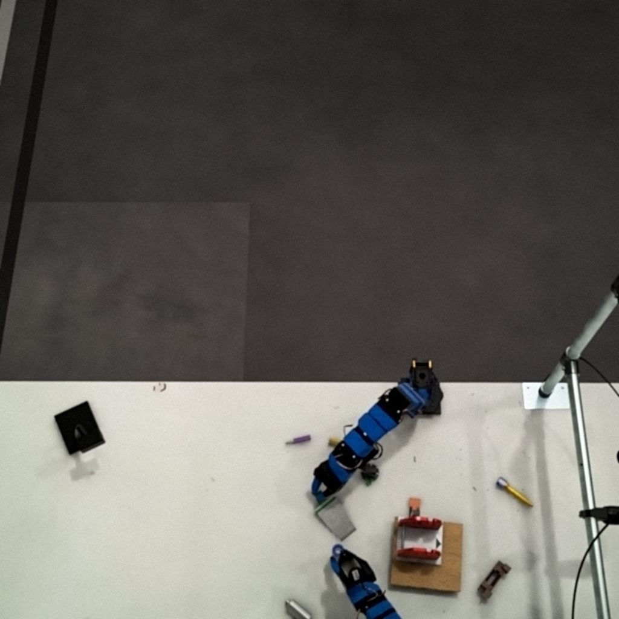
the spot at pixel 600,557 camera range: 1.68 meters
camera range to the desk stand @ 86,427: 2.04 meters
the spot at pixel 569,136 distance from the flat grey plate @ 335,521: 1.95 meters
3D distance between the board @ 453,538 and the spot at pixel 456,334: 1.13 meters
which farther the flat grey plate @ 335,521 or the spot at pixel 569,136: the spot at pixel 569,136
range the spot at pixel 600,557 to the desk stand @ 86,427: 1.16 meters
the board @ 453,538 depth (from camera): 1.91 meters
